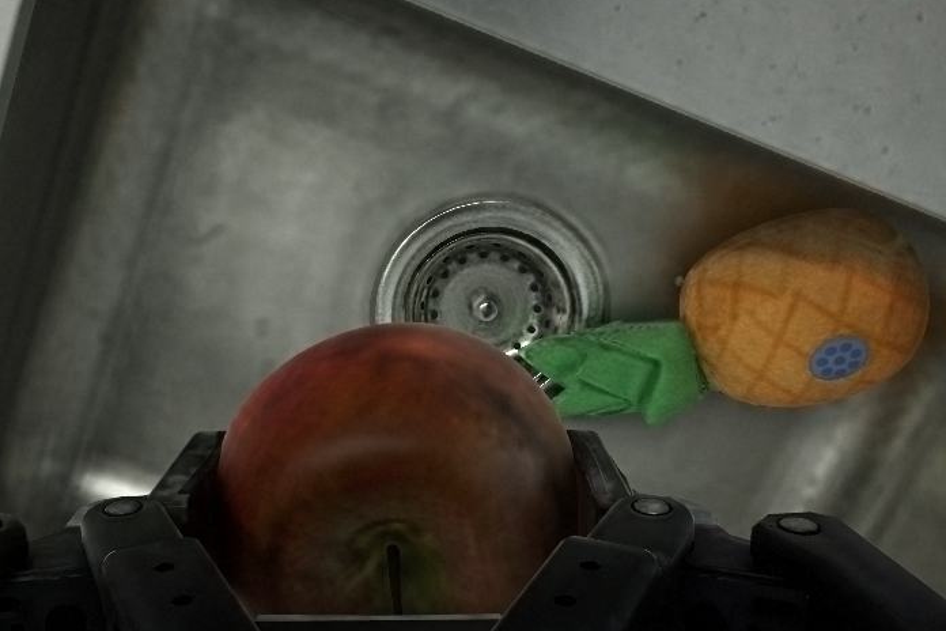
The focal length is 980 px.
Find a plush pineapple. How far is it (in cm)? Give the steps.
Pixel: (818, 336)
Edges: (560, 391), (924, 270)
Apparent size = √((924 - 560)² + (391 - 270)²) = 384 px
Real size ≈ 16.0 cm
Distance = focal length × real size / apparent size = 980 × 16.0 / 384 = 40.8 cm
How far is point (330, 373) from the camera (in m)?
0.158
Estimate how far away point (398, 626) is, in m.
0.115
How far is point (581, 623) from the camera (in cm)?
10.0
